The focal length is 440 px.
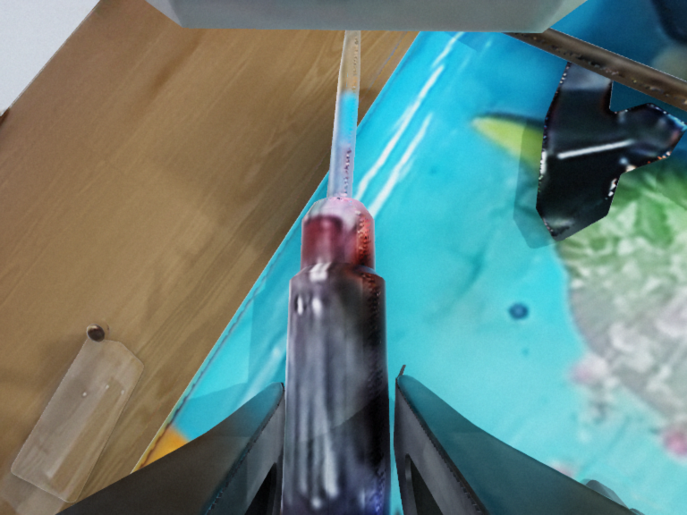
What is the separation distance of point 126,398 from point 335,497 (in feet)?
1.42

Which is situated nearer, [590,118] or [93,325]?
[590,118]

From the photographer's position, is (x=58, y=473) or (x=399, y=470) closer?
(x=399, y=470)

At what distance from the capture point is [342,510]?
8.4cm

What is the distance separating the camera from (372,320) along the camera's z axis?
0.323 feet

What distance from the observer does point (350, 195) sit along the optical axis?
116 millimetres

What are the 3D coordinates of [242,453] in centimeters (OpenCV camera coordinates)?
(-1.4, 2.7, 6.2)

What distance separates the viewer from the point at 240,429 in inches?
2.78

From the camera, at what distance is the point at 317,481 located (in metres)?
0.09

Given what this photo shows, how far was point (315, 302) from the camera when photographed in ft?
0.32

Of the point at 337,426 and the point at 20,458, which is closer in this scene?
the point at 337,426

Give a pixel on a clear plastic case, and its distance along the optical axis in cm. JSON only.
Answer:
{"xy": [62, 442], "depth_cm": 44.7}

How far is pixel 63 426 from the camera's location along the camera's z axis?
17.79 inches

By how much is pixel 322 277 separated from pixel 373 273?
0.49 inches

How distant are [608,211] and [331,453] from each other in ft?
0.29

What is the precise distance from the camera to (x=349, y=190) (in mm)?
116

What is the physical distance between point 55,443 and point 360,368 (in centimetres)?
49.2

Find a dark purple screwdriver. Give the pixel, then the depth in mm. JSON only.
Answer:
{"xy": [333, 425], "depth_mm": 89}

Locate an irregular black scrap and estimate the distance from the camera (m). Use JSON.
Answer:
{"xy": [585, 179], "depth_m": 0.112}

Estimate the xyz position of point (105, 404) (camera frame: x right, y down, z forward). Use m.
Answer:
(-0.243, 0.150, 0.449)
